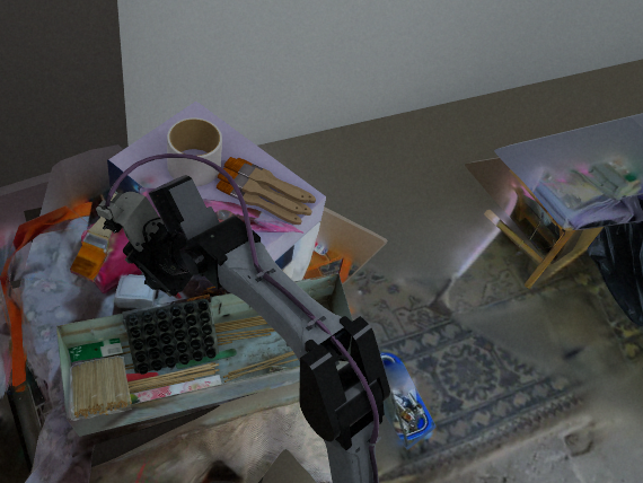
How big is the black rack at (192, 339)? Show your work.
Real span ≈ 13.5 cm
Edges: (128, 343), (214, 326)
Span in the image = √((214 − 128)² + (343 − 326)²) = 88 px
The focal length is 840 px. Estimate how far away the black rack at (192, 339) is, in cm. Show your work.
Depth = focal length × real span ÷ span in the image = 840 × 13.5 ÷ 88 = 128.9 cm
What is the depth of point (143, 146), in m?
1.392
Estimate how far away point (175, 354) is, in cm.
134.4
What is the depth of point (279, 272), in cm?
102.4
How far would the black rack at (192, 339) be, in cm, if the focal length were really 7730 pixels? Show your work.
Depth = focal length × real span ÷ span in the image = 7730 × 13.5 ÷ 88 = 1185.9 cm
